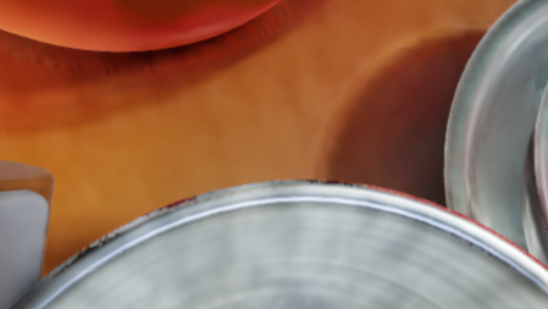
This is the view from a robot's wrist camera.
Check if the surface at (66,78) is closer to camera than the surface at (359,291).
A) Yes B) No
B)
How long would a straight line from the surface at (66,78) to the surface at (37,203) be?
A) 8.2 cm B) 16.1 cm C) 31.8 cm
B)
Between the surface at (105,92) and the surface at (0,242), which is nearer the lens?
A) the surface at (105,92) B) the surface at (0,242)
B)
Tell me the distance between the camera and the surface at (194,152).
A) 22.4 cm B) 10.4 cm C) 48.5 cm D) 105.1 cm
A)
